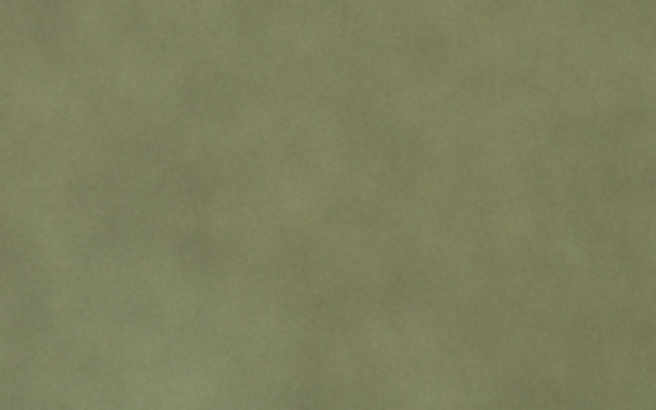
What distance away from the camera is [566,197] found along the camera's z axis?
0.100 metres

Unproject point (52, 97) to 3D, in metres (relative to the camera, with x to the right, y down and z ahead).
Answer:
(-0.017, -0.007, 0.102)

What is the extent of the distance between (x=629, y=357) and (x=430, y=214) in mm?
15

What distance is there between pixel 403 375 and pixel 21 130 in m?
0.028

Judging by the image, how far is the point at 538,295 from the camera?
0.099m

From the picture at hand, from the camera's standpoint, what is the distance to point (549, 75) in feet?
0.333

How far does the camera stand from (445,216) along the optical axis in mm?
100

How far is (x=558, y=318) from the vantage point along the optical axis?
0.099 meters

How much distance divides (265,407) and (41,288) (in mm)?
16

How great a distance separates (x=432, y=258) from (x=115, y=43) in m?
0.024

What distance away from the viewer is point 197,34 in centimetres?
10.2

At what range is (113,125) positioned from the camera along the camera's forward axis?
0.101m

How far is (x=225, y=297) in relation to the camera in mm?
100

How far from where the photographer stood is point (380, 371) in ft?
0.324

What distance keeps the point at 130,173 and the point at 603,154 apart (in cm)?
2.9

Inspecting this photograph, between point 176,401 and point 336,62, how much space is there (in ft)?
0.077

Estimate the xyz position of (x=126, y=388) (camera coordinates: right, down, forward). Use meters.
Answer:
(-0.012, 0.011, 0.099)

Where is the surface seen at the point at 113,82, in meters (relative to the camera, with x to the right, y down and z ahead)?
(-0.013, -0.008, 0.102)
